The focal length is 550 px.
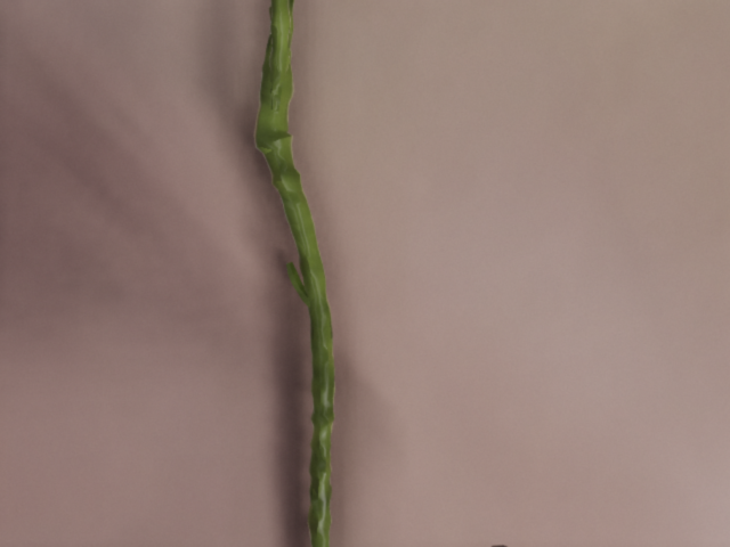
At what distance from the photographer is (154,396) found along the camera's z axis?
13.4cm

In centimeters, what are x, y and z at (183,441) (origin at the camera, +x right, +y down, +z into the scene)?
(-4.5, 4.2, 13.6)

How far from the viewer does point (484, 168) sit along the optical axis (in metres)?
0.13

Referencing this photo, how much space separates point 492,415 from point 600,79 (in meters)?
0.08

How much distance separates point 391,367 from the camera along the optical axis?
135 mm

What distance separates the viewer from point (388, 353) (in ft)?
0.44

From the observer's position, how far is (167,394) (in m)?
0.13

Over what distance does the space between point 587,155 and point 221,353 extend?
0.10 m

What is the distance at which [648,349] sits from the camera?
13.7 centimetres

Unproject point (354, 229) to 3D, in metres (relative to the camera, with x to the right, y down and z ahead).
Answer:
(-0.003, -0.010, 0.130)

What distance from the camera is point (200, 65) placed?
0.12 m

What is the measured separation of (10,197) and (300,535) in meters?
0.11

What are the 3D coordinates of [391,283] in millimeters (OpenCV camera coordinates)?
(6, 2, 132)

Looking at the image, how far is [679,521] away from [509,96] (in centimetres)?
11.9

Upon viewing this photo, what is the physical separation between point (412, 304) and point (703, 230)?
73mm

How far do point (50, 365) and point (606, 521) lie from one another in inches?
5.74

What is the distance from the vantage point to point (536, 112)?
127mm

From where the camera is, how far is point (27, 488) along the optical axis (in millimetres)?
136

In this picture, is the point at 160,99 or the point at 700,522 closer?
the point at 160,99
